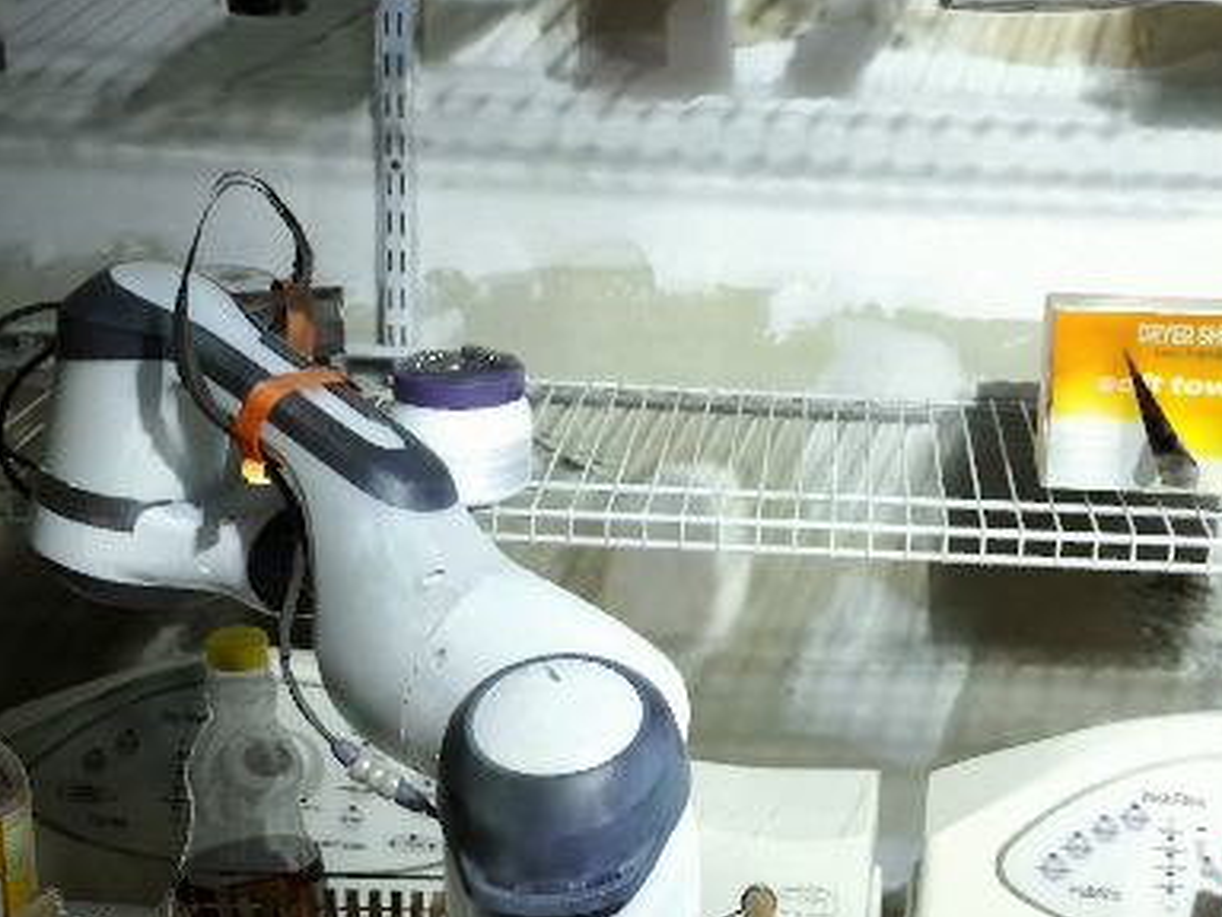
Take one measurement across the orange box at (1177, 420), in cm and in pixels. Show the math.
Physical size ≈ 14.0 cm
Opposite edges: (1174, 493), (1183, 296)
Apparent size = sqrt((1183 - 1174)^2 + (493 - 296)^2) = 197 px
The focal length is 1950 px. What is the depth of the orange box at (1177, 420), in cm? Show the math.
Depth = focal length * physical size / apparent size = 1950 * 14.0 / 197 = 138.6 cm
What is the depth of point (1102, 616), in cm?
167.9
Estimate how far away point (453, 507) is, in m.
0.971
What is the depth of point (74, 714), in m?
1.408
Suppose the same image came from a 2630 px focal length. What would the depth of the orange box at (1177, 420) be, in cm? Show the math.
Depth = focal length * physical size / apparent size = 2630 * 14.0 / 197 = 186.9 cm
